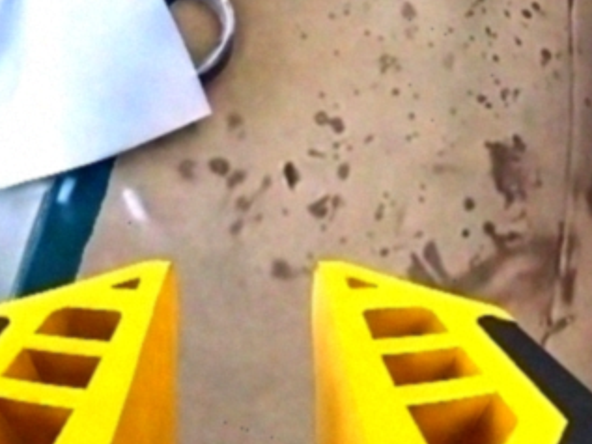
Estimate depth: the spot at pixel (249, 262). 0.292 m
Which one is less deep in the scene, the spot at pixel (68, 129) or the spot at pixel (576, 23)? the spot at pixel (68, 129)
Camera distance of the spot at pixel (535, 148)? 0.317 m
